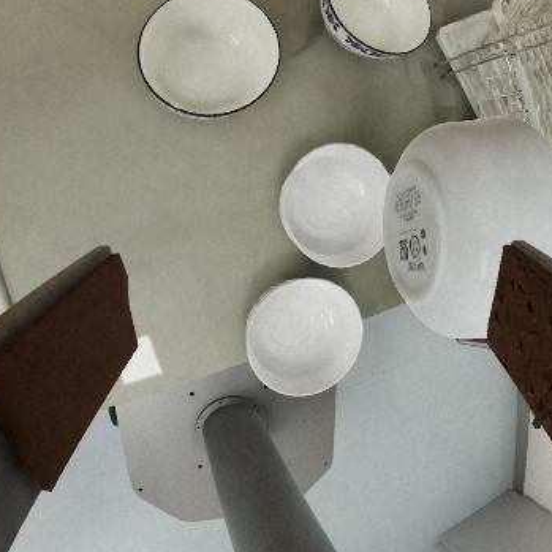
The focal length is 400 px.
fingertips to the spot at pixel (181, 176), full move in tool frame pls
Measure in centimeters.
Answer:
The fingertips will meet the spot at pixel (181, 176) after a gripper-frame move of 14.7 centimeters to the left, 2.3 centimeters down and 37.2 centimeters forward.
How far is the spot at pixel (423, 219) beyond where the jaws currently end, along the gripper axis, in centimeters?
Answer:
I'd say 12.3 centimeters.
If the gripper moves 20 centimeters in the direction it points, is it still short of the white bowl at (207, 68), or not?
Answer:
yes
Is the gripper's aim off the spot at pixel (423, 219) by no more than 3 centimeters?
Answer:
no
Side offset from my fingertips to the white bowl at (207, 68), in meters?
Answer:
0.119 meters to the left to line up with the white bowl at (207, 68).
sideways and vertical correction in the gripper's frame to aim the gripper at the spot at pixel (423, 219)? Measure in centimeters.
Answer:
Aligning the claw with the spot at pixel (423, 219) in the end effector's frame takes 6.0 centimeters to the right and 1.3 centimeters down.
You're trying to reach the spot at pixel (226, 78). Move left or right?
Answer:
Left for the spot at pixel (226, 78).
